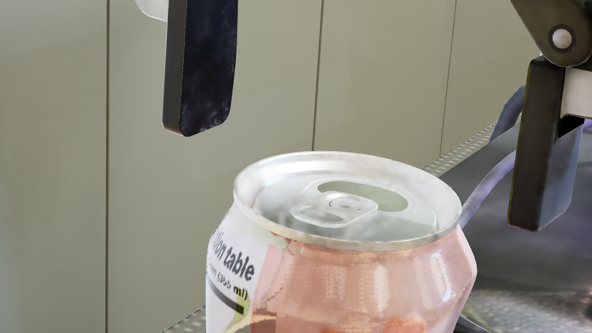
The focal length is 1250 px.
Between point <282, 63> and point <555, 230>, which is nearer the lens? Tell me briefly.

Depth-wise, of point <555, 230> and point <282, 63>, the nearer is point <555, 230>.

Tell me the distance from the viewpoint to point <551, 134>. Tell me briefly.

Measured from the camera, point <551, 134> is 0.26 metres away.

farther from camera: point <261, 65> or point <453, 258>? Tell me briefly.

Between point <261, 65> and point <453, 258>, the greater distance from the camera belongs to point <261, 65>.

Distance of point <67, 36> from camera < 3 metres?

Yes.

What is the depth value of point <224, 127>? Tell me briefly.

Point <224, 127> has a depth from the camera of 2.07 metres.

